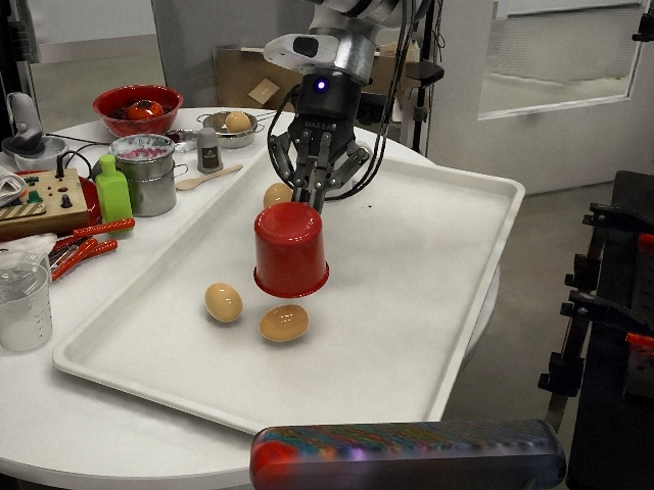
Please report the distance between the lens and the small grey shaker at [212, 156].
1) 61 centimetres
2) 13 centimetres
3) 132 centimetres
4) 28 centimetres
Answer:
3) 132 centimetres
Please report the distance between the lens and the red cup at [301, 249].
1) 12 centimetres
2) 88 centimetres
3) 45 centimetres
4) 23 centimetres
Answer:
2) 88 centimetres
Please report the distance between the lens and the red bowl at [158, 127].
1) 76 centimetres
2) 141 centimetres
3) 264 centimetres
Answer:
2) 141 centimetres
Please report the distance between the lens and the metal kitchen utensil at [240, 142].
1) 260 centimetres
2) 141 centimetres
Answer:
2) 141 centimetres
Please report the distance between the lens and the red handled utensil at [89, 248].
1) 111 centimetres
2) 57 centimetres
Answer:
1) 111 centimetres
